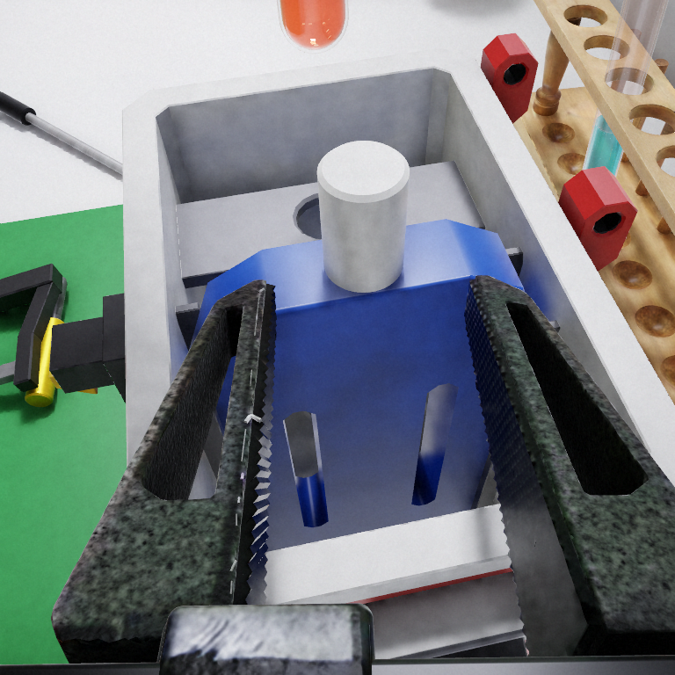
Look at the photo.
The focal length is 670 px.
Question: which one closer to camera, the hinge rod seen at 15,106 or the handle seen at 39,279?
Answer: the handle

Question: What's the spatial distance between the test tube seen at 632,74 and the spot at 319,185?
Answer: 23.6 centimetres

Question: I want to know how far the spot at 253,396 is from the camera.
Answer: 9.3 centimetres

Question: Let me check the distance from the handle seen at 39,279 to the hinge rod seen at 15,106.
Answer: 17.6 centimetres

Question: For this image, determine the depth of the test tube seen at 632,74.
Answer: 30.2 centimetres

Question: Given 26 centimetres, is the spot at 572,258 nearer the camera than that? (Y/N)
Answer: Y

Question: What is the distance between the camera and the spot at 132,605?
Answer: 6.5 centimetres

